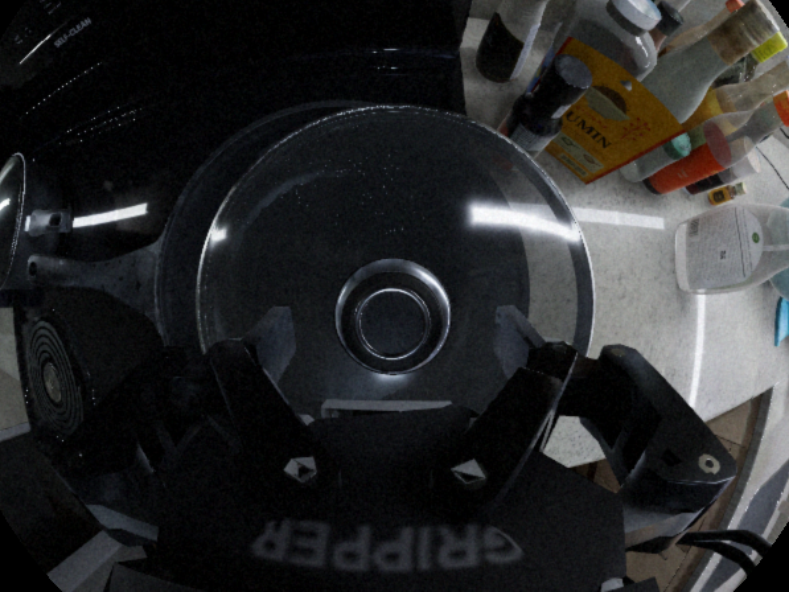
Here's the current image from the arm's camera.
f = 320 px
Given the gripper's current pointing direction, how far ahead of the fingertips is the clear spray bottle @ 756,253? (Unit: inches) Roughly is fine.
2 in
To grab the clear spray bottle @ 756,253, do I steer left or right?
right
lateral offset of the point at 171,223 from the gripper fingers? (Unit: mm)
left 169 mm
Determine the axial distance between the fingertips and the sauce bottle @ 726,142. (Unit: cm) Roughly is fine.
8 cm
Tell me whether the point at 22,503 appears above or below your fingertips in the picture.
below
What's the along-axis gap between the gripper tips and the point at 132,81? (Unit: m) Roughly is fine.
0.16 m
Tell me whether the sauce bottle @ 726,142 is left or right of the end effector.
right
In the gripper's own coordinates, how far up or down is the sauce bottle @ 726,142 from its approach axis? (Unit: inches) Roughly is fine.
up 5 in
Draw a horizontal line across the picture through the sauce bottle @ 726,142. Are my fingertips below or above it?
below
